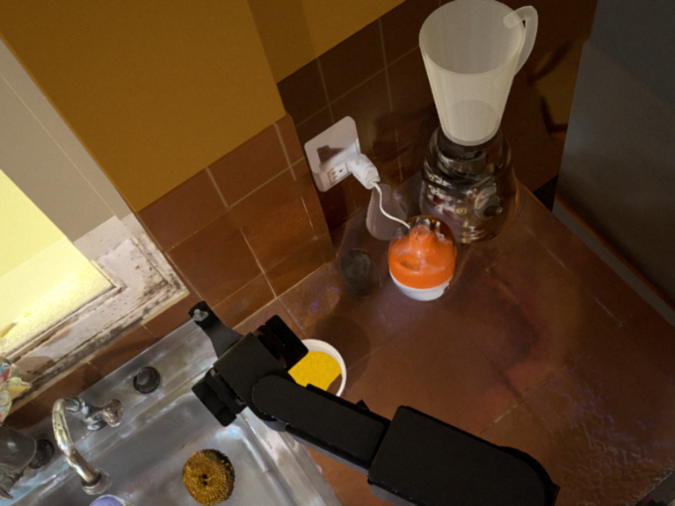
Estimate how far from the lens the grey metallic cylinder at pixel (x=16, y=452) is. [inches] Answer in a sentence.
The distance between the lens and the grey metallic cylinder at pixel (x=16, y=452) is 42.9 inches.
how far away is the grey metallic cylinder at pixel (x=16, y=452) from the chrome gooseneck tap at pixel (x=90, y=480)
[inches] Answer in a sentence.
The real-world distance between the chrome gooseneck tap at pixel (x=90, y=480) and the grey metallic cylinder at pixel (x=16, y=452) is approximately 7.6 inches.
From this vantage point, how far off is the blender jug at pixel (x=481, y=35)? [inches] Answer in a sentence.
The camera is separated from the blender jug at pixel (x=481, y=35) by 39.6 inches.
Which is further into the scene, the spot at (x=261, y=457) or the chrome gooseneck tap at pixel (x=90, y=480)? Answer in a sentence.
For the spot at (x=261, y=457) versus the chrome gooseneck tap at pixel (x=90, y=480), the deeper object is the spot at (x=261, y=457).
